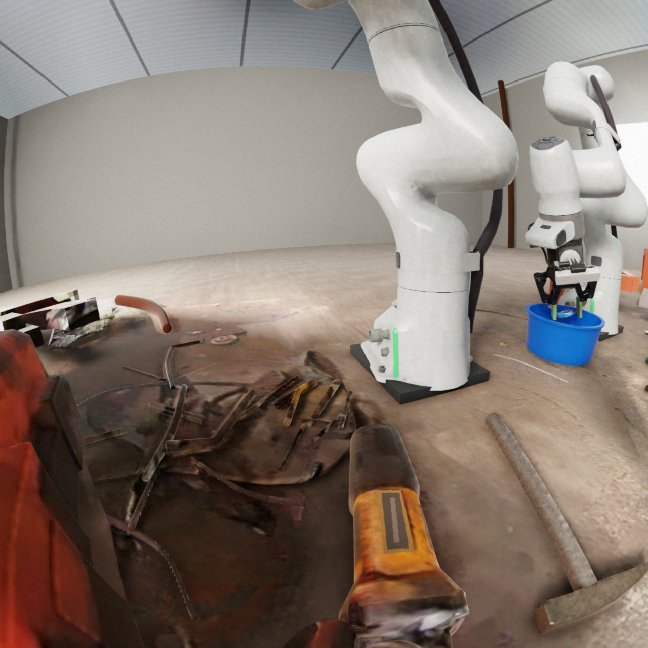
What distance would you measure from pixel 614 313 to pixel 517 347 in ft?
1.15

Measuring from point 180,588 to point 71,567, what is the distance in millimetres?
127

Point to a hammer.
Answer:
(571, 551)

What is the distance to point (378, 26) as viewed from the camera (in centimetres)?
28.8

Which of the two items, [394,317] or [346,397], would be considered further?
[394,317]

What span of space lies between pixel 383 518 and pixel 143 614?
0.648ft

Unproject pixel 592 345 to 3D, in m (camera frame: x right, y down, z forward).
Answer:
(0.516, 0.040, 0.456)

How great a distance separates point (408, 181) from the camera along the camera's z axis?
15.70 inches

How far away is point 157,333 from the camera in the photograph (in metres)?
0.78

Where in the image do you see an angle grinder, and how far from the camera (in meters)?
(422, 605), 0.108 meters

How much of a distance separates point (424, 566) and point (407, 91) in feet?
1.57

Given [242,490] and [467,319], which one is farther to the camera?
[467,319]

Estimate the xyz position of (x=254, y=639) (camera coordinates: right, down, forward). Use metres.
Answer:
(-0.046, 0.210, 0.133)

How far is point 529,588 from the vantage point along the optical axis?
0.14 m

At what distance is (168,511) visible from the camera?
243 millimetres

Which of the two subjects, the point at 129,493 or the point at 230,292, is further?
the point at 230,292

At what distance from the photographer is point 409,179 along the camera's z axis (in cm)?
39.6

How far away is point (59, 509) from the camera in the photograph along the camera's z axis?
0.274ft

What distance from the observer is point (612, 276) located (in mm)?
555
